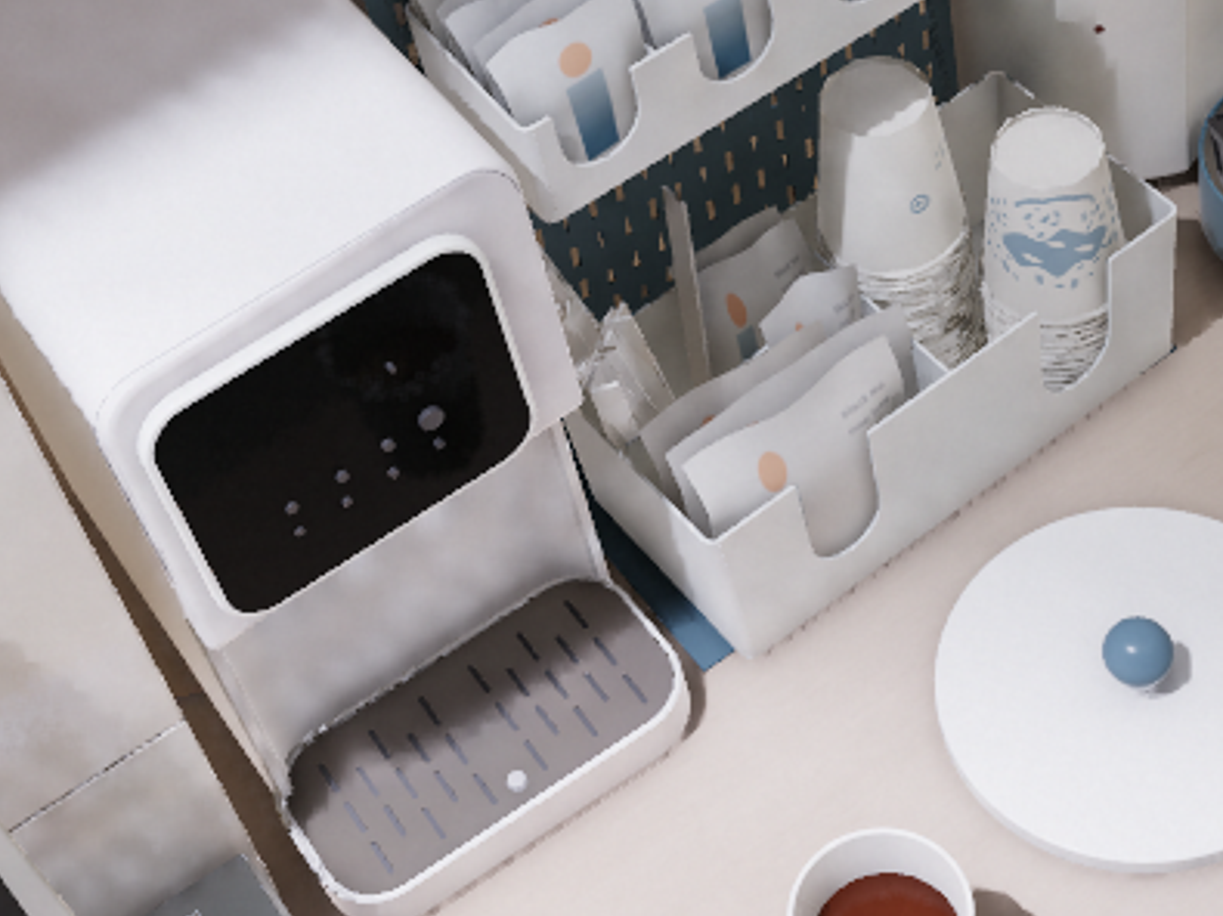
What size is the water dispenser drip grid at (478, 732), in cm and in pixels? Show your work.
Actual size: about 17.9 cm
Endpoints: (311, 844), (640, 625)
Apparent size = sqrt((640 - 311)^2 + (844 - 625)^2) = 395 px
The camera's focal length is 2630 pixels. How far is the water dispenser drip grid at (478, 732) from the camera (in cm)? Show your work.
Depth = focal length * actual size / apparent size = 2630 * 17.9 / 395 = 119.2 cm
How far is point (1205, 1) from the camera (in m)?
1.294
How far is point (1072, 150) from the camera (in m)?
1.215
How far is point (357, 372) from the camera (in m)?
0.994
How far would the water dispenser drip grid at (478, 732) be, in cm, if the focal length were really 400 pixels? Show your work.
Depth = focal length * actual size / apparent size = 400 * 17.9 / 395 = 18.1 cm
